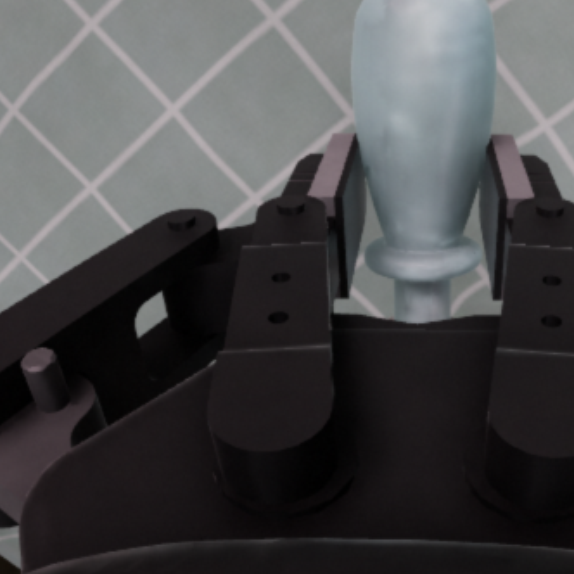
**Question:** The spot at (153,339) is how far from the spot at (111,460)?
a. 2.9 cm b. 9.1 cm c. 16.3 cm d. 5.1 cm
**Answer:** d.

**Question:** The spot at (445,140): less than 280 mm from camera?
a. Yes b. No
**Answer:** a.

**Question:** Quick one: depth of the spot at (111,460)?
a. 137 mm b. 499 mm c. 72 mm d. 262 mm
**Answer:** c.

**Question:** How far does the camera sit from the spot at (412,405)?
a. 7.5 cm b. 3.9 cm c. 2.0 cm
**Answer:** a.

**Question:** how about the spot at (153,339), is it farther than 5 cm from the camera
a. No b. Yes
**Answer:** b.

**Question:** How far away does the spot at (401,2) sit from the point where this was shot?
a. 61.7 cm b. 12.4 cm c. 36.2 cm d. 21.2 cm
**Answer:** b.

